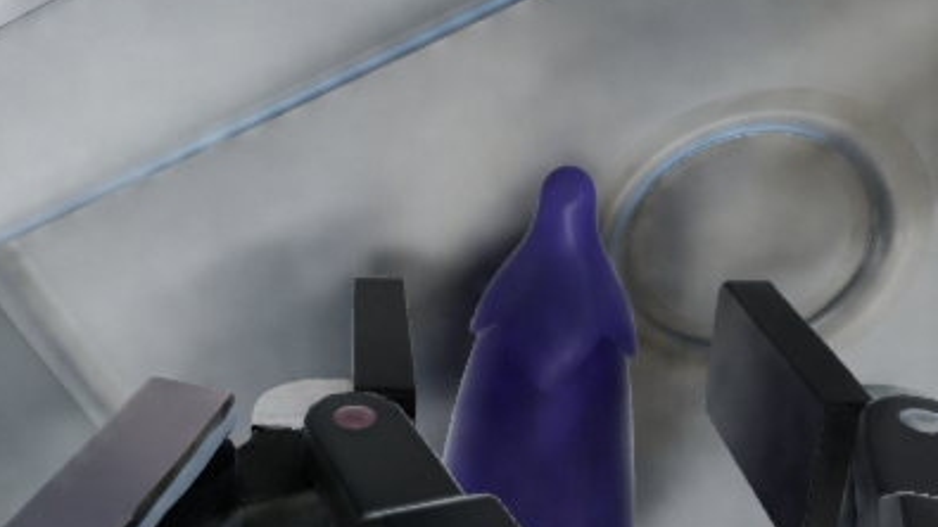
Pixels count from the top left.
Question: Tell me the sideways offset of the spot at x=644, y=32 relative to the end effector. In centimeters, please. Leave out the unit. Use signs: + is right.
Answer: +1.0

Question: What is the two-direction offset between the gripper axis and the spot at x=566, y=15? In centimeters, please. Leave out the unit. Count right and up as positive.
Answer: (-0.1, +4.4)

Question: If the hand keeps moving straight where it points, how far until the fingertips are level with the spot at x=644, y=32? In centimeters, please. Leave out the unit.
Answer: 0.5

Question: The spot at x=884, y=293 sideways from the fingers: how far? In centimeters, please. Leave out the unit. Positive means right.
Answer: +5.3

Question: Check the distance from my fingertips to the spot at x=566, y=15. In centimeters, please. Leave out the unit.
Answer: 4.4

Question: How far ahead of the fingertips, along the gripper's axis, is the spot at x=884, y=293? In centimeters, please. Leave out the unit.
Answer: 1.1

